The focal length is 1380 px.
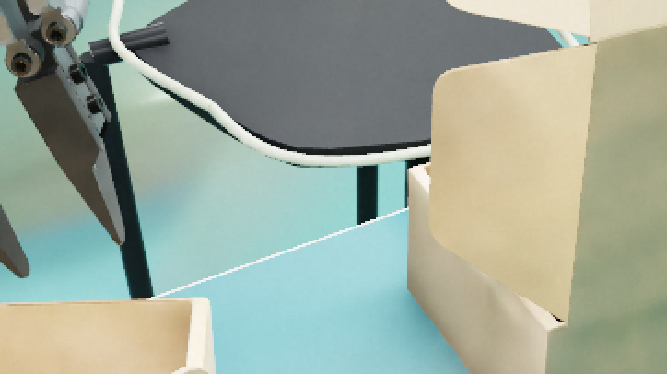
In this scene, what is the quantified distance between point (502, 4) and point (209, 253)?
144.6cm

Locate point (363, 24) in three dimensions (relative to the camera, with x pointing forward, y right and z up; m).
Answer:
(1.259, 0.028, 0.149)

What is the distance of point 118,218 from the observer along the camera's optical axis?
0.396 m

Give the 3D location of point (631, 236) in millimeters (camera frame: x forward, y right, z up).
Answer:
(416, 90, -15)

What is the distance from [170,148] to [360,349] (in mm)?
1534

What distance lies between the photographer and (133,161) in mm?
1986

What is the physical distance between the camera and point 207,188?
75.73 inches

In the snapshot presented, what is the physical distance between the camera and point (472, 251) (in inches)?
16.75

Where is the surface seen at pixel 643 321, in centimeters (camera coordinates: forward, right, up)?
(44.1, 9.9, -4.3)

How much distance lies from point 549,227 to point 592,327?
1.69 inches

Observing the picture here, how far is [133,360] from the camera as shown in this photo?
0.452 meters

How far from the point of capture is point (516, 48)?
1.217 meters

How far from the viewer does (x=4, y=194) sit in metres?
1.920

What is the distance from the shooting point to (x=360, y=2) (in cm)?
129.7

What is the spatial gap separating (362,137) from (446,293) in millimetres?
606

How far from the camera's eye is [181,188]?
192.5 cm

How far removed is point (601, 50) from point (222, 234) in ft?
4.856
